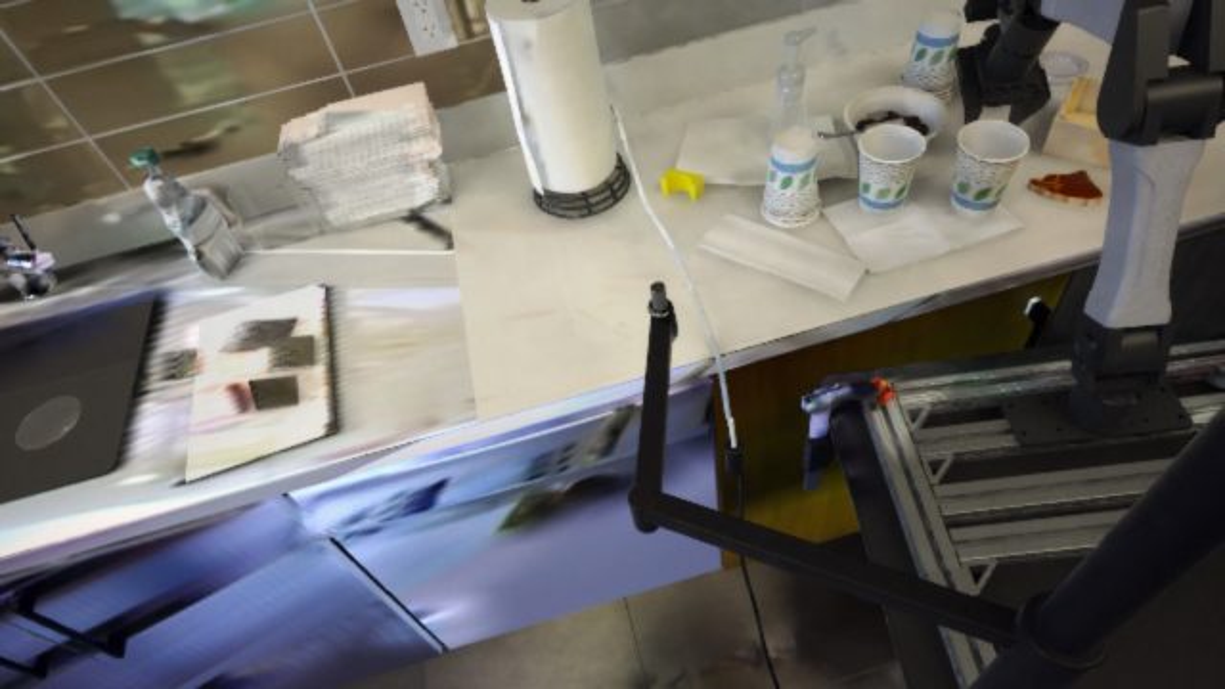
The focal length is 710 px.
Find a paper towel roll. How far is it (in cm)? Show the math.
Pixel: (563, 94)
Edge pixels: (511, 101), (602, 78)
Span in the image = √((602 − 511)² + (101 − 78)²) = 94 px
Real span ≈ 13.8 cm
Distance = focal length × real span / span in the image = 710 × 13.8 / 94 = 104.2 cm
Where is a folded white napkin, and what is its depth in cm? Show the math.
Pixel: (822, 261)
Edge pixels: (710, 229), (857, 282)
Span in the image = √((857 − 710)² + (282 − 229)²) = 156 px
Real span ≈ 23.4 cm
Distance = focal length × real span / span in the image = 710 × 23.4 / 156 = 106.5 cm
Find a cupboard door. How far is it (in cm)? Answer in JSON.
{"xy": [100, 603], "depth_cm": 104.5}
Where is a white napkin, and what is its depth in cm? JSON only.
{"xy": [919, 219], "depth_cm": 103.0}
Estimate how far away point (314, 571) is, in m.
1.121
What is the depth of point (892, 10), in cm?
129.8
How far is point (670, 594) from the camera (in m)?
1.609
